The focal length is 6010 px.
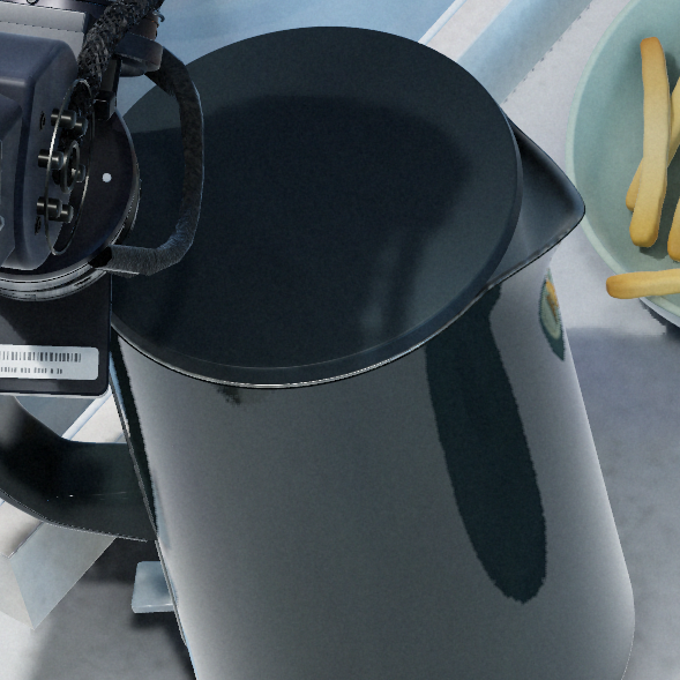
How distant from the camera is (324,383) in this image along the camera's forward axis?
1.70 metres

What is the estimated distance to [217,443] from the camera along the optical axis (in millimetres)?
1735

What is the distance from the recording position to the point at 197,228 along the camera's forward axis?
1.74 meters

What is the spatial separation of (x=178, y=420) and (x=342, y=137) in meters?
0.10

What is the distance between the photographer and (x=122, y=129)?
1.56m

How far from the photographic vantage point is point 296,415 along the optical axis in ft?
5.62

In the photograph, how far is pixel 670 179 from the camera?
2.01 m

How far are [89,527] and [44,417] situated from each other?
0.07m

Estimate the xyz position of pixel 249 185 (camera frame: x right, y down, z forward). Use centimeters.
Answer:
(-2.6, -4.5, 174.4)

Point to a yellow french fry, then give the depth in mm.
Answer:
(618,283), 1930 mm

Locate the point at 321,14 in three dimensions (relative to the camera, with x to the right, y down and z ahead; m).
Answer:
(-0.006, -0.106, 1.957)

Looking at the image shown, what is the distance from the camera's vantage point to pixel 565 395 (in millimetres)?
1792

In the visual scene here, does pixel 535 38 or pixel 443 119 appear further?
pixel 535 38

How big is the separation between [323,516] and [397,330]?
7.6cm

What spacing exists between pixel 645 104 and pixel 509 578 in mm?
259

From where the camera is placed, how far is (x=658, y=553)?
75.58 inches

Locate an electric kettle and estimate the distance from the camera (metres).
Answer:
(361, 539), 1.760 metres

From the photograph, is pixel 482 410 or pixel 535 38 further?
pixel 535 38
